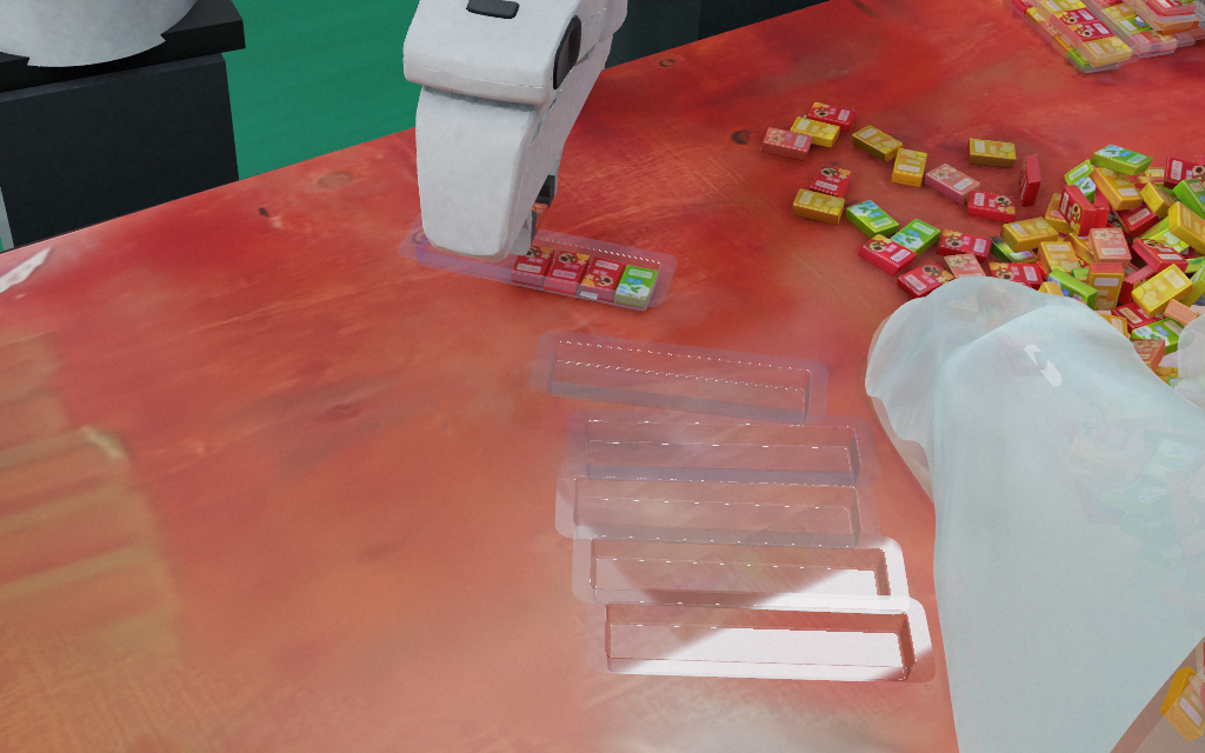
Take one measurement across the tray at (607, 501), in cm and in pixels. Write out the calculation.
True size ≈ 13.8 cm
Edge pixels: (555, 500), (877, 512)
Size in pixels = √((877 - 555)² + (512 - 500)²) = 322 px
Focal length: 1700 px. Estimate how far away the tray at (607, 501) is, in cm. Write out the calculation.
Distance from the camera = focal length · true size / size in pixels = 1700 · 13.8 / 322 = 72.9 cm
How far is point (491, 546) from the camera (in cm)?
72.2
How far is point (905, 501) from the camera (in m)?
0.75
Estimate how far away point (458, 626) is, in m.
0.69
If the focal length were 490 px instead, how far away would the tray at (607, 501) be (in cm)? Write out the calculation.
Distance from the camera = focal length · true size / size in pixels = 490 · 13.8 / 322 = 21.0 cm
